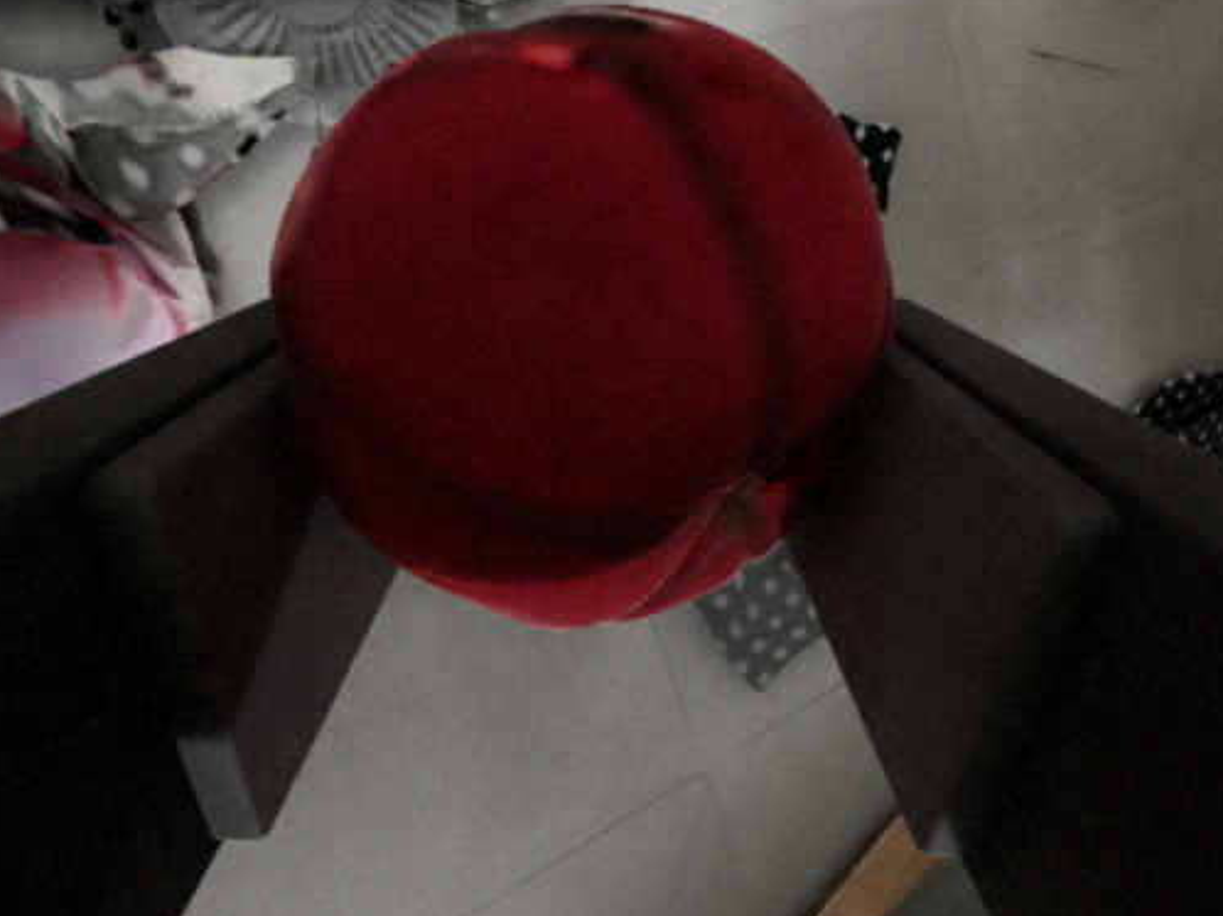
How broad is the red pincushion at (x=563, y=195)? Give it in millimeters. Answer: 39
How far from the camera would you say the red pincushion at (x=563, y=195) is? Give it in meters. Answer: 0.031
